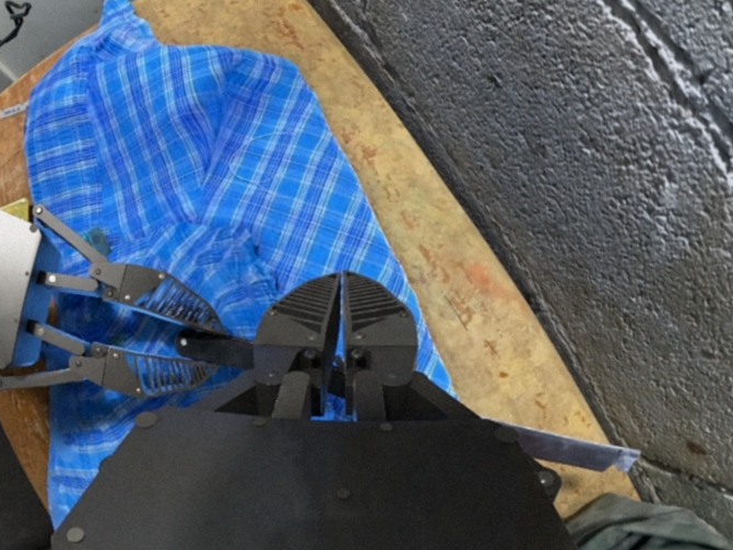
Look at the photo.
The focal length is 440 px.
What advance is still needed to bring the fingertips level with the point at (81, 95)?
13.2 cm
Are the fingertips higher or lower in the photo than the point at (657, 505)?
higher
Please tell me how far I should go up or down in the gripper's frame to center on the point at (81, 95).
10.1 cm up
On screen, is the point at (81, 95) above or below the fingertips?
above
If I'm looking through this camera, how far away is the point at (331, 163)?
32.3 cm
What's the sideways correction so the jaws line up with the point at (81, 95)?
21.0 cm left
